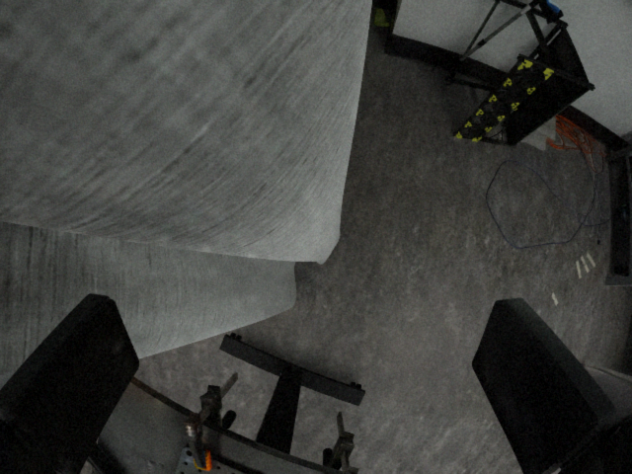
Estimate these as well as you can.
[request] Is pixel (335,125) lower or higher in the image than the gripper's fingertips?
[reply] higher
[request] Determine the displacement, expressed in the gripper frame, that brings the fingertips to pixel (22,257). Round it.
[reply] 11 cm left; 1 cm up; 1 cm forward
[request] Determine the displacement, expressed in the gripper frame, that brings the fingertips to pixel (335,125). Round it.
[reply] 1 cm right; 4 cm up; 6 cm forward
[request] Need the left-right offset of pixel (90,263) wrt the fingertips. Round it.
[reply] 11 cm left
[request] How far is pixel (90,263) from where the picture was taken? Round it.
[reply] 12 cm
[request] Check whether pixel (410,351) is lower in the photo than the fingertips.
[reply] yes
